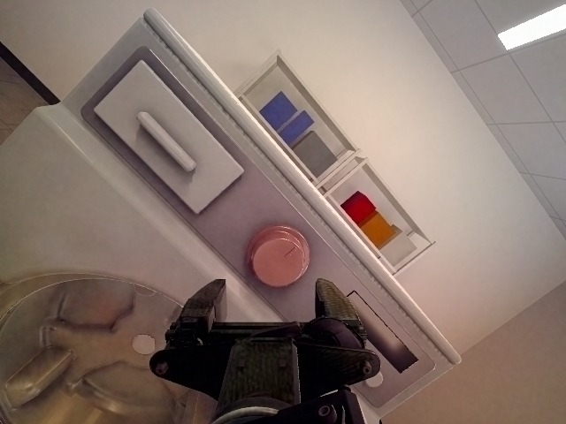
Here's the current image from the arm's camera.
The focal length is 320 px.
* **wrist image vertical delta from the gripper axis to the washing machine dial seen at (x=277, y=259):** 1.4 cm up
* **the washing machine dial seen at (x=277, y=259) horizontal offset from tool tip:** 0.3 cm to the right
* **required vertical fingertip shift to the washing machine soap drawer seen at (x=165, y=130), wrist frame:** 10.6 cm up
